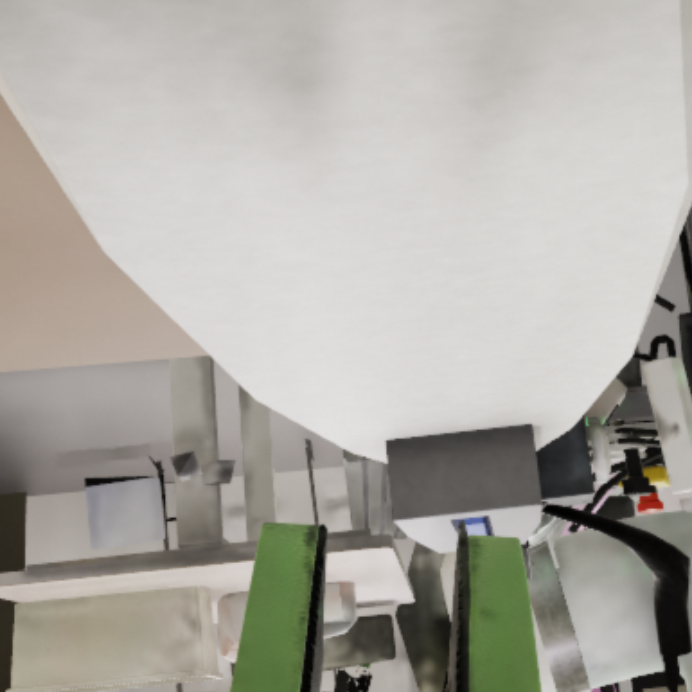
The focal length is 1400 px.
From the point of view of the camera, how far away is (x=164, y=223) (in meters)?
0.21

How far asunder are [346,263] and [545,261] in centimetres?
3.7

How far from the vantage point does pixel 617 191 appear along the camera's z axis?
0.703 ft

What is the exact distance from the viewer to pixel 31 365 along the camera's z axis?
865mm

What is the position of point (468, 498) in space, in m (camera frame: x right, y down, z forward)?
(0.036, 0.045, 0.414)

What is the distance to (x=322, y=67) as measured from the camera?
0.530 feet

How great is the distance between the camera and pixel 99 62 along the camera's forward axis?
0.511 ft

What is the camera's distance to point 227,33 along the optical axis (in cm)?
15.1

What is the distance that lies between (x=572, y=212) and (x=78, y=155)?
0.268 ft

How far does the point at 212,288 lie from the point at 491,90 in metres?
0.09

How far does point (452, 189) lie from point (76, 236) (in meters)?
0.46

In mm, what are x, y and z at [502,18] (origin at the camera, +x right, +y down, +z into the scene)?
(17, -36, 153)

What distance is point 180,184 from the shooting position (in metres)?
0.20

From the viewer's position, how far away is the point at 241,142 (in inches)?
7.18

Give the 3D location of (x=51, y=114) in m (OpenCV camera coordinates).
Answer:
(-0.035, -0.028, 0.169)

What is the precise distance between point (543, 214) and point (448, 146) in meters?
0.04

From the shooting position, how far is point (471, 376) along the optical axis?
0.34m
